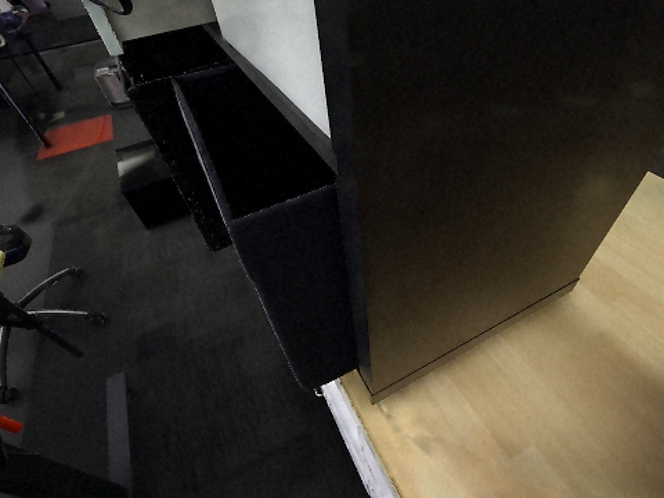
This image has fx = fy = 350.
Q1. Quick one: depth of point x=540, y=291?
[A] 51 cm
[B] 107 cm
A1. A

Q2. Could you tell me how far apart point x=540, y=291 and point x=547, y=141 really are?
[A] 87 cm
[B] 147 cm
[C] 31 cm
[D] 52 cm
A2. C

Q3. Depth to point x=133, y=406, please.
[A] 300 cm
[B] 144 cm
A3. B

